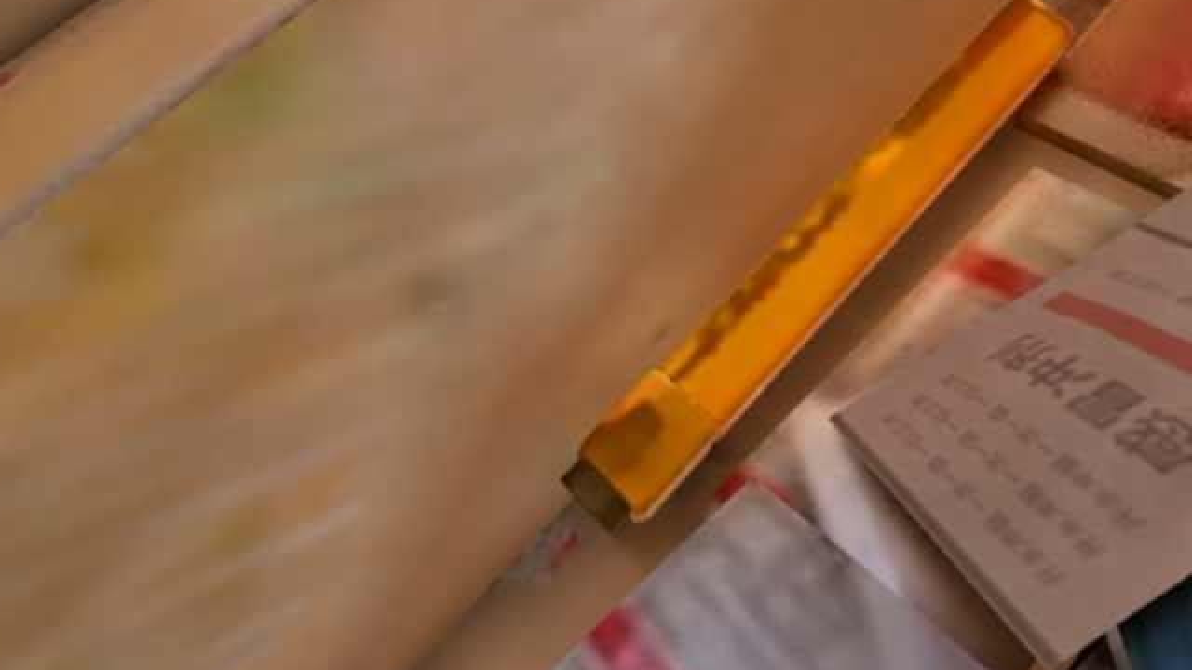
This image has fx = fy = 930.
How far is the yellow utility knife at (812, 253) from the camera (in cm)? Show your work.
Actual size ~ 1.5 cm
Edge pixels: (789, 231), (852, 290)
Size in pixels = sqrt((852 - 789)**2 + (290 - 231)**2) = 86 px
Depth = focal length * actual size / size in pixels = 930 * 1.5 / 86 = 16.2 cm
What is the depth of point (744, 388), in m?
0.15
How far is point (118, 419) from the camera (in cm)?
9.2
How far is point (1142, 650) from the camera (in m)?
0.12
